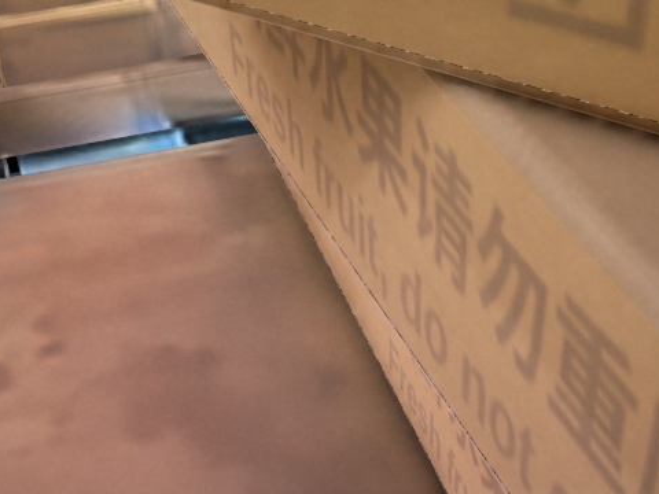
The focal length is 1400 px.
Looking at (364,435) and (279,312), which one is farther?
(279,312)

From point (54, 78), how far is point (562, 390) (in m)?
1.286

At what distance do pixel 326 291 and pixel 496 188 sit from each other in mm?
307

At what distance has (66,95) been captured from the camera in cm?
144.0

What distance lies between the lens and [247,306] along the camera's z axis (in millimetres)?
514

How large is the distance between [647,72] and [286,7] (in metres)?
0.060

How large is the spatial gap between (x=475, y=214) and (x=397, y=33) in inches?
1.25

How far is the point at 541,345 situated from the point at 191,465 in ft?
0.854

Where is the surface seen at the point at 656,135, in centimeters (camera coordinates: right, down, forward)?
(4.8, -1.6, 20.4)

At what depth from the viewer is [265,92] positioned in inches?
12.52

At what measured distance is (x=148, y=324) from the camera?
509 mm

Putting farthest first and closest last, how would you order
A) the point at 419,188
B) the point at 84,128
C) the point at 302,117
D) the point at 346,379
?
the point at 84,128 → the point at 346,379 → the point at 302,117 → the point at 419,188

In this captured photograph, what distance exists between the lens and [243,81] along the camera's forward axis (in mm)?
333

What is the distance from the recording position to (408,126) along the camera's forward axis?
0.241 metres

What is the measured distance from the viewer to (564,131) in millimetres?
206

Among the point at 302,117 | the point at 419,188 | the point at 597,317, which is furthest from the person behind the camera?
the point at 302,117

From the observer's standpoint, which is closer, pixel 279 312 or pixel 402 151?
pixel 402 151

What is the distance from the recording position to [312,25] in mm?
224

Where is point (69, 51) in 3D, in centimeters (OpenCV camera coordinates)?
(-26.5, -20.0, 142.8)

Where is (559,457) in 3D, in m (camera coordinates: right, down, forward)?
(0.036, 0.033, 0.221)

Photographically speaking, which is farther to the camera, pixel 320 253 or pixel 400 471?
pixel 320 253

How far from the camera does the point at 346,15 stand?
219 millimetres

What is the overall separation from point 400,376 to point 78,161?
1094 mm
